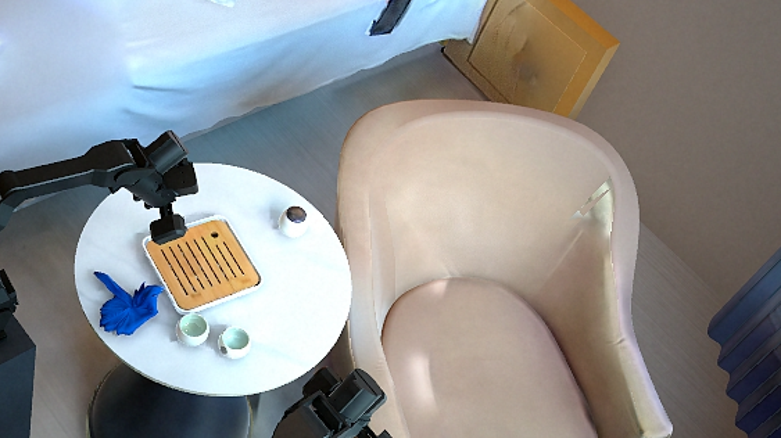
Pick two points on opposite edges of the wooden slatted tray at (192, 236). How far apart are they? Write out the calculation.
Actual size ~ 18.7 cm
Edges: (162, 278), (241, 249)
Size in the image = sqrt((241 - 162)**2 + (278 - 249)**2) = 84 px
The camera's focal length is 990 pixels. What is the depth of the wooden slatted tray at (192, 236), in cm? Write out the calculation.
Depth = focal length * actual size / size in the image = 990 * 18.7 / 84 = 220.4 cm
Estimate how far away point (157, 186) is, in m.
1.811
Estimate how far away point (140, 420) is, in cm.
245.9
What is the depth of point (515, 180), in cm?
264.6
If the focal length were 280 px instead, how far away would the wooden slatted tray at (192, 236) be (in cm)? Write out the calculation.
Depth = focal length * actual size / size in the image = 280 * 18.7 / 84 = 62.3 cm
